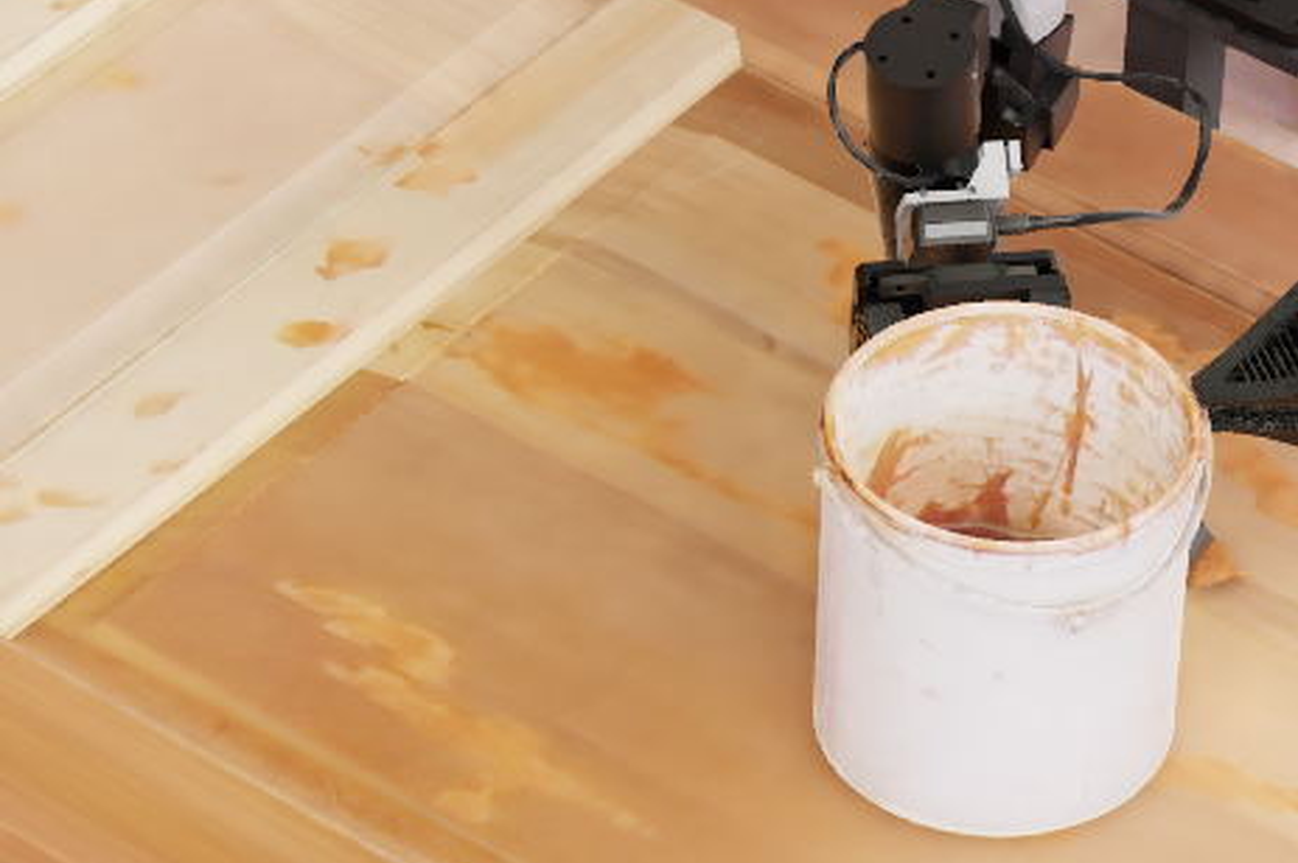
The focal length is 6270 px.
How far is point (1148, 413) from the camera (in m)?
3.02
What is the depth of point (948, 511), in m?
3.10
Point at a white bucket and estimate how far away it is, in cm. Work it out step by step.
Position in the image: (960, 696)
Endpoints: (976, 834), (1029, 303)
Span in the image = √((1029 - 976)² + (834 - 303)²) = 534 px
Actual span ≈ 25.7 cm
Depth = focal length · actual span / span in the image = 6270 · 25.7 / 534 = 301.8 cm
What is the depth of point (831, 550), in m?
2.96
